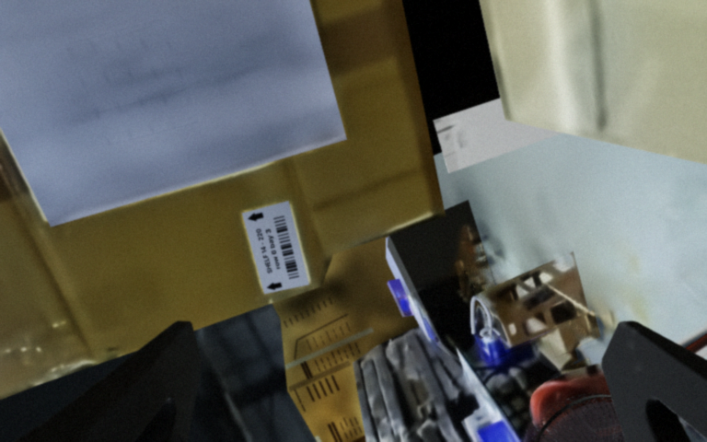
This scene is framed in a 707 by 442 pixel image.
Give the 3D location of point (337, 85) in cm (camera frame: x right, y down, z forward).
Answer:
(-1.6, -13.2, 43.1)

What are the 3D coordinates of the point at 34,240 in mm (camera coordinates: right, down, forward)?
(-301, 19, 417)

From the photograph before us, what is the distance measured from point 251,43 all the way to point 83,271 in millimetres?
273

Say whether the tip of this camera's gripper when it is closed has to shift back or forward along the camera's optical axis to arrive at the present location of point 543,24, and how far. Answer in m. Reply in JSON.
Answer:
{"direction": "forward", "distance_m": 0.182}

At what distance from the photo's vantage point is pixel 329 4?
1.357ft

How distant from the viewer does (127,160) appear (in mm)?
414

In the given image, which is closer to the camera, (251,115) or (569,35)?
(569,35)

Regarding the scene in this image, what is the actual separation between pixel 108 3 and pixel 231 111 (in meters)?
0.134

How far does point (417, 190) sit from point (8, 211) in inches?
15.41

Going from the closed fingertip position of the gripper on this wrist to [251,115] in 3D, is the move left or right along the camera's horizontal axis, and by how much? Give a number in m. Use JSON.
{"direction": "left", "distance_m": 0.108}

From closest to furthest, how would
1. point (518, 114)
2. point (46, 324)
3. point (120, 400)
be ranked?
point (120, 400), point (518, 114), point (46, 324)

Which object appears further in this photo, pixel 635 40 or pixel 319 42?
pixel 319 42

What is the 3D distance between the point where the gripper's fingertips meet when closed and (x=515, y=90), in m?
0.297

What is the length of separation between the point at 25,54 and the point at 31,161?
0.092 metres

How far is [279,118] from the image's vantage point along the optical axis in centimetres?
42.9

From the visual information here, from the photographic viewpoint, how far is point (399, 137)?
45.3cm

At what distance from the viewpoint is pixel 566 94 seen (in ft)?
0.931

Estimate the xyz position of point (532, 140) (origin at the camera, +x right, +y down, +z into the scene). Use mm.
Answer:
(208, -94, 514)

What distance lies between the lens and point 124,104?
1.323 feet

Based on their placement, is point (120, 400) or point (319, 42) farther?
point (319, 42)

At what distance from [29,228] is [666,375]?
491 millimetres

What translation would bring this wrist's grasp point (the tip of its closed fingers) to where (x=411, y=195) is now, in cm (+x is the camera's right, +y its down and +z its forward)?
(5.1, -5.3, 37.3)

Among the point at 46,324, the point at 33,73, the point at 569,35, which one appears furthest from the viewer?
the point at 46,324

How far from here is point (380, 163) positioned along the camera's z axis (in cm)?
45.6

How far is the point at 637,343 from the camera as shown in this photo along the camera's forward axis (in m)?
0.086

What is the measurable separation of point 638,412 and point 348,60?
39.7 centimetres

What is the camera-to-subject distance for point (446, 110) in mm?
796
